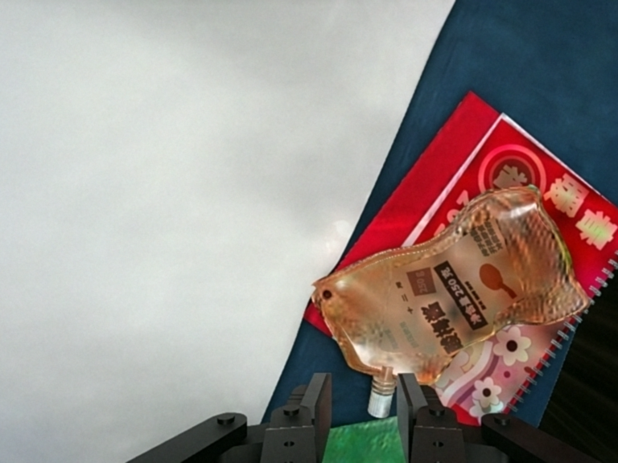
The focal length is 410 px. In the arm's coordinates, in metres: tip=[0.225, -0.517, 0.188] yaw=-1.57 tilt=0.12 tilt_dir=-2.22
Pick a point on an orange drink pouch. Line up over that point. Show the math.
Orange drink pouch: pixel (397, 319)
Spot straight below the gripper: (347, 317)
Gap right in the image: about 0.036 m
Gap up in the image: about -0.002 m
Image right, in the arm's axes = (cos(yaw), sin(yaw)) = (cos(-1.57), sin(-1.57)) = (0.001, -1.000)
Image up, in the arm's axes = (-sin(yaw), cos(yaw)) = (1.000, 0.001)
Move = gap right * image right + gap up * image up = 0.036 * (0.001, -1.000) + (-0.002) * (1.000, 0.001) = (-0.002, -0.036) m
Target = tip + move = (0.225, -0.517) + (-0.002, -0.036) = (0.223, -0.553) m
Distance to move = sqrt((-0.002)^2 + (-0.036)^2) = 0.036 m
Lined up already (within 0.02 m)? 0.036 >= 0.02, so no
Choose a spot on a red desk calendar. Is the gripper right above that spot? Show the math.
Red desk calendar: pixel (602, 234)
Spot straight below the gripper: (347, 317)
Gap right in the image: about 0.196 m
Gap up in the image: about 0.058 m
Image right, in the arm's axes = (cos(yaw), sin(yaw)) = (cos(-1.57), sin(-1.57)) = (0.001, -1.000)
Image up, in the arm's axes = (-sin(yaw), cos(yaw)) = (1.000, 0.001)
Move = gap right * image right + gap up * image up = 0.196 * (0.001, -1.000) + 0.058 * (1.000, 0.001) = (0.058, -0.196) m
Target = tip + move = (0.225, -0.517) + (0.058, -0.196) = (0.283, -0.713) m
Distance to move = sqrt(0.058^2 + (-0.196)^2) = 0.204 m
Lined up (within 0.02 m)? 0.204 >= 0.02, so no
